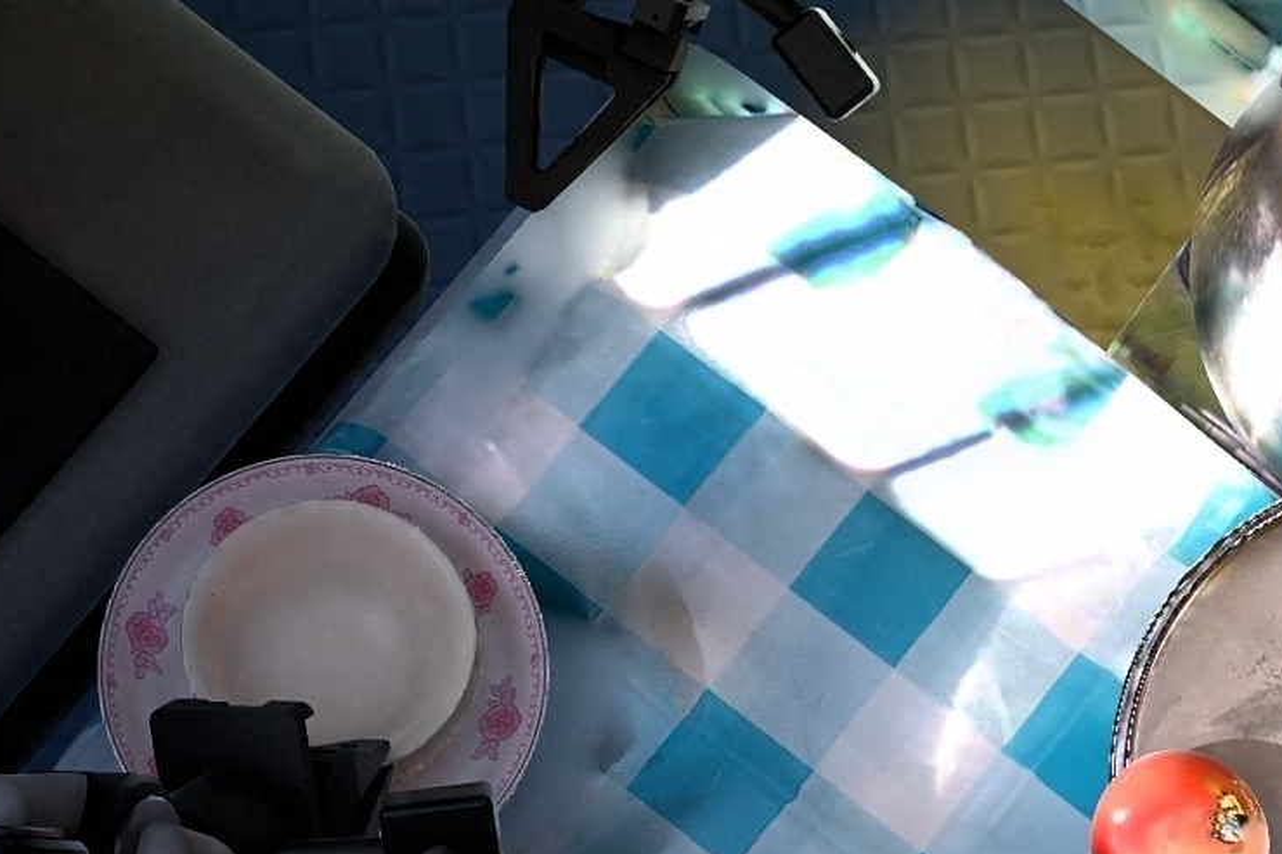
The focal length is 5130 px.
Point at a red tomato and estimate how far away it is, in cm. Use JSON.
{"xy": [1171, 841], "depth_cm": 194.0}
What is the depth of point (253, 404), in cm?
221.3
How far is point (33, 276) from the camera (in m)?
2.18
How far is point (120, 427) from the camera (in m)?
2.17
